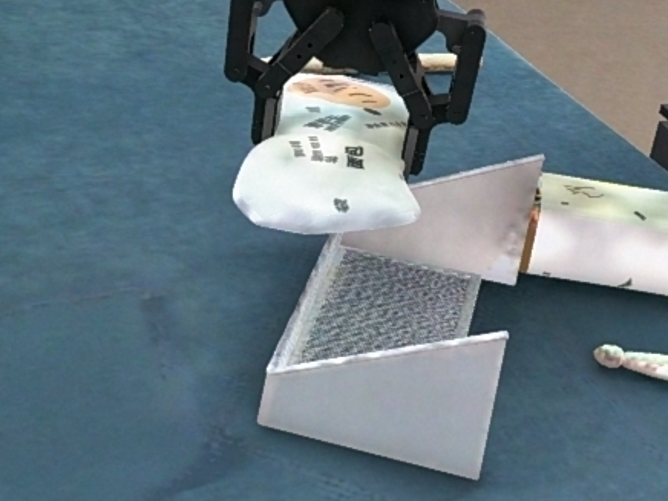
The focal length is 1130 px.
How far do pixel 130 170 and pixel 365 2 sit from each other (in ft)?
1.056

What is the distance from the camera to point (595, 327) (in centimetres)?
74.4

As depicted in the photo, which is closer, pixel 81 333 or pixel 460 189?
pixel 81 333

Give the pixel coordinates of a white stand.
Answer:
(417,388)

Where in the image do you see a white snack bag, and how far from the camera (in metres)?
(331,163), 0.618 metres

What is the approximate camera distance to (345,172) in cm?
61.4

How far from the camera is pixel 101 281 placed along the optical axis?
0.742 meters

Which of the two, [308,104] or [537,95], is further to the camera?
[537,95]

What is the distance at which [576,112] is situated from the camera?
101.6 cm

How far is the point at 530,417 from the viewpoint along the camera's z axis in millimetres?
663

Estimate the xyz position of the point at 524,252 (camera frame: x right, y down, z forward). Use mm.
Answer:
(130, 1, 766)

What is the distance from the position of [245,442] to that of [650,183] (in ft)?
1.483

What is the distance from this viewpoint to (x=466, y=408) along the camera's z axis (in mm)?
590

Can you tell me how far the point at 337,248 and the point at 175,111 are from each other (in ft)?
0.783

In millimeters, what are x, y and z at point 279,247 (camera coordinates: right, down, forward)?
(-37, -2, 792)

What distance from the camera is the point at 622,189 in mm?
777

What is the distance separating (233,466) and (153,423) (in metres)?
0.055

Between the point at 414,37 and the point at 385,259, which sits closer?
the point at 414,37

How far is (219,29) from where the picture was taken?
3.606 ft
